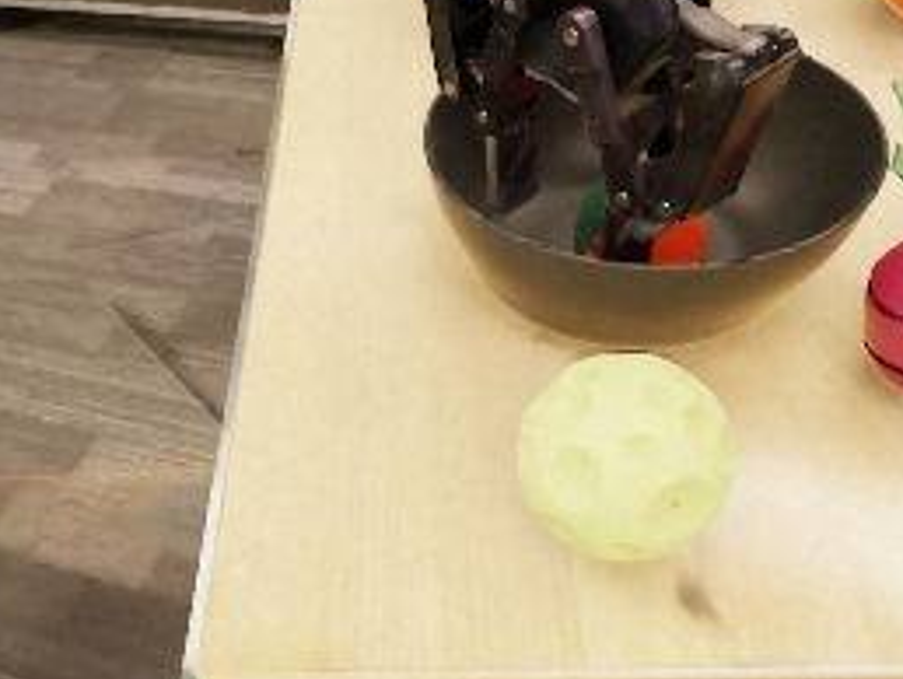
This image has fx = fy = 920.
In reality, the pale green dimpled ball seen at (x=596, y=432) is six centimetres wide.
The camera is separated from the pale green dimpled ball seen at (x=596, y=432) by twenty-six centimetres.
